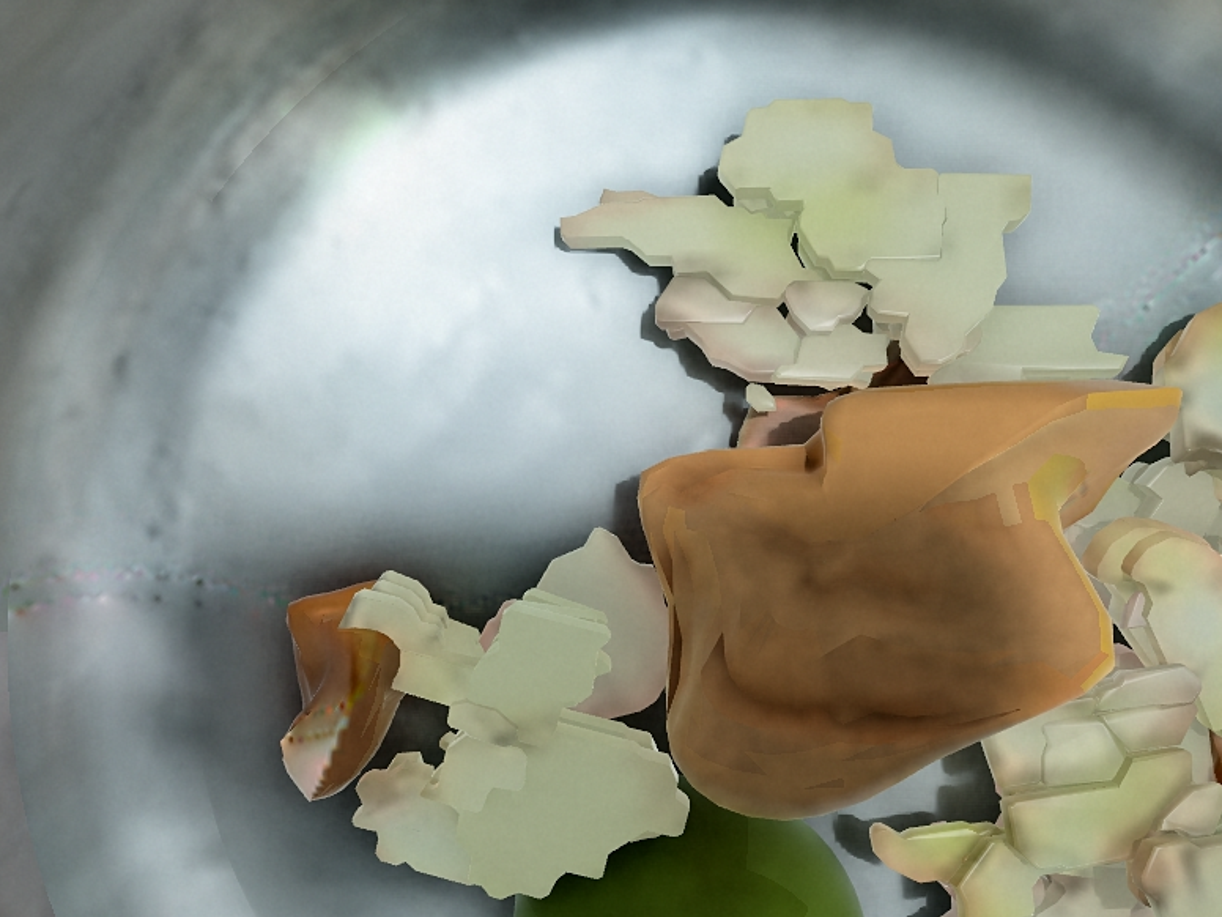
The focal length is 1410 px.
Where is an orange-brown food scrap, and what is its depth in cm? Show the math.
Position in the image: (331, 697)
Opposite edges: (339, 790), (349, 586)
Span in the image = √((349 - 339)² + (790 - 586)²) = 204 px
Physical span ≈ 2.9 cm
Depth = focal length · physical span / span in the image = 1410 · 2.9 / 204 = 20.0 cm
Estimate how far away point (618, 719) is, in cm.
21.0
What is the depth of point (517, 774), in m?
0.191
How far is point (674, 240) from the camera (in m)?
0.193
